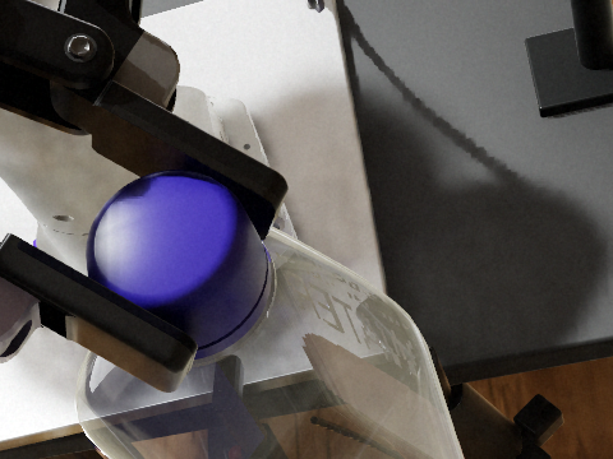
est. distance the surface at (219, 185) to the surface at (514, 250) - 71 cm
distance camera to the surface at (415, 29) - 106 cm
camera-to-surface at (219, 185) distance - 24 cm
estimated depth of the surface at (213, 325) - 23 cm
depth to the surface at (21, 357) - 97 cm
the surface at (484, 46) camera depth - 104 cm
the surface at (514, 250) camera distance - 93 cm
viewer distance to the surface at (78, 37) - 24 cm
